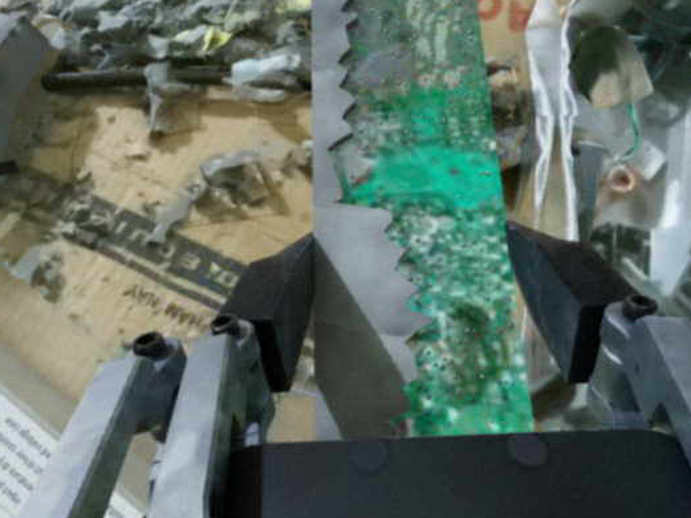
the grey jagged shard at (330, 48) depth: 0.144 meters.
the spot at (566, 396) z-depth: 0.172 meters.
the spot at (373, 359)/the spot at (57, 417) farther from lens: The spot at (57, 417).
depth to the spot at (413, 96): 0.139 meters.
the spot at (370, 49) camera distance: 0.146 meters.
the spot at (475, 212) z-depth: 0.126 meters.
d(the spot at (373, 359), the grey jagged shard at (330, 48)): 0.110 meters.
